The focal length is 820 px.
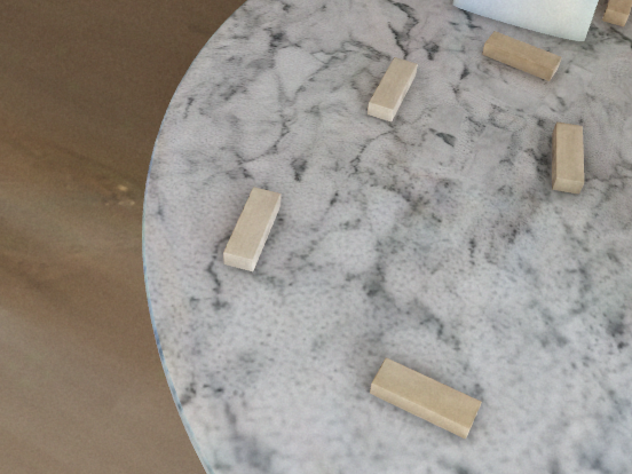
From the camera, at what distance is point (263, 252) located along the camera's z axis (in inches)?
26.39

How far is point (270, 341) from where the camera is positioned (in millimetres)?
617

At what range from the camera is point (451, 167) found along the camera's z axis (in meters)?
0.743

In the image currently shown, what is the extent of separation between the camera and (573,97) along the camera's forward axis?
2.669 feet

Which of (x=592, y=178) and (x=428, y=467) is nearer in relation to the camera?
(x=428, y=467)

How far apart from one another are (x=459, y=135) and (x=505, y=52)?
124mm

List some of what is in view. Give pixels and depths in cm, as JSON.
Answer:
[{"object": "wooden block", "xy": [380, 100], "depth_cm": 77.3}]

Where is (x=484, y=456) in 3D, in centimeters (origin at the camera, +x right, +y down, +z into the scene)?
(11.7, 15.2, 56.6)

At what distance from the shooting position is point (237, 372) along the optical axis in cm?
59.8

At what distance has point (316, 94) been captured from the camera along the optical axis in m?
0.797

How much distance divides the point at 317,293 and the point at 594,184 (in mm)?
282

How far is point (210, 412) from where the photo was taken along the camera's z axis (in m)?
0.577

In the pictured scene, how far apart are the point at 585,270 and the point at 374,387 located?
0.715 ft

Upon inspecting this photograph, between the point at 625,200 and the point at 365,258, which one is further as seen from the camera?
the point at 625,200

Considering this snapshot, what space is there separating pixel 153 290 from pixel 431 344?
21.8cm

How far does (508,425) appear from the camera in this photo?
1.908ft

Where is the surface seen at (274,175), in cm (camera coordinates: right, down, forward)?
(-3.7, -5.4, 72.6)

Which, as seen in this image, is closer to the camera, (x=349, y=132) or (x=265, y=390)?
(x=265, y=390)
